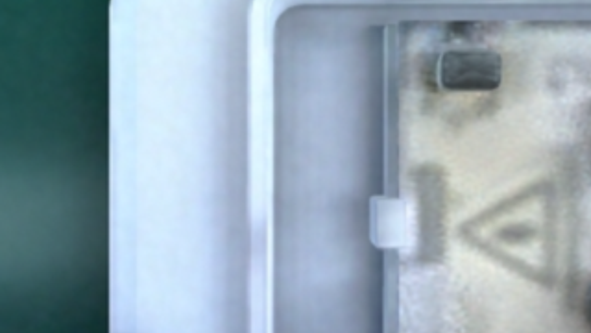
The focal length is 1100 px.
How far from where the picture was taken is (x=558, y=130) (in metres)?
0.125

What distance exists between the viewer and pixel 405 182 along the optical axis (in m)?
0.125

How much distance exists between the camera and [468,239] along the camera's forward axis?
0.411 feet

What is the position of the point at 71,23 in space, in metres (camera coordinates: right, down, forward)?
(-0.028, -0.018, 0.136)

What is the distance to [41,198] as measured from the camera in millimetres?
136

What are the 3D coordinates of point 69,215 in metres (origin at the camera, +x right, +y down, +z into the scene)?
(-0.028, 0.006, 0.136)

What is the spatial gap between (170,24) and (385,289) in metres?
0.044

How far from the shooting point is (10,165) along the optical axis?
13.6 centimetres

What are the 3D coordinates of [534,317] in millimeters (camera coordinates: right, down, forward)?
(26, 17, 125)

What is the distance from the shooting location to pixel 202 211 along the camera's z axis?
0.107 meters

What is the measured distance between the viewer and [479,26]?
12.5 cm

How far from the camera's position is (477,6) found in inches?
5.24

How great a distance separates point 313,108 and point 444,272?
0.082 feet

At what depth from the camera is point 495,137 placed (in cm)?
12.5
